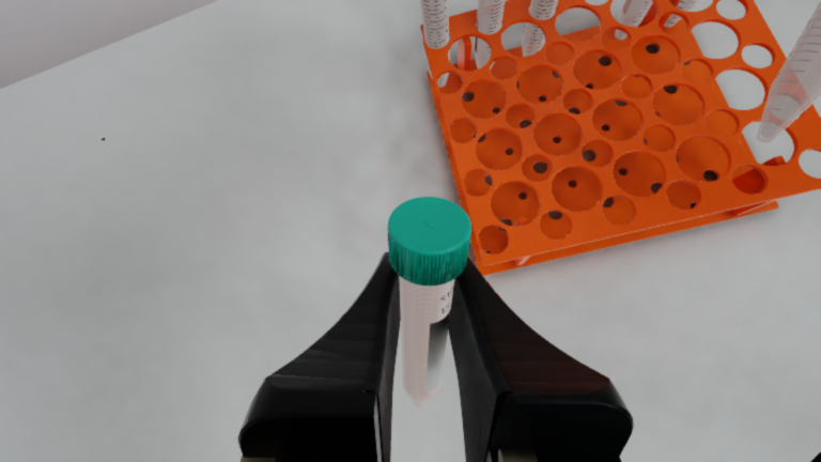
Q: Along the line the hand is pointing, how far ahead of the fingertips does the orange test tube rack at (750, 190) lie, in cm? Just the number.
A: 10.7
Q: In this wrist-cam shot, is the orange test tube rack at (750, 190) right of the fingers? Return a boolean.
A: True
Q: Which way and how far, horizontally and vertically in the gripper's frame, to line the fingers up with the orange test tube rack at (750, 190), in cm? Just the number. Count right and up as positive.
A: (20.6, -2.0)
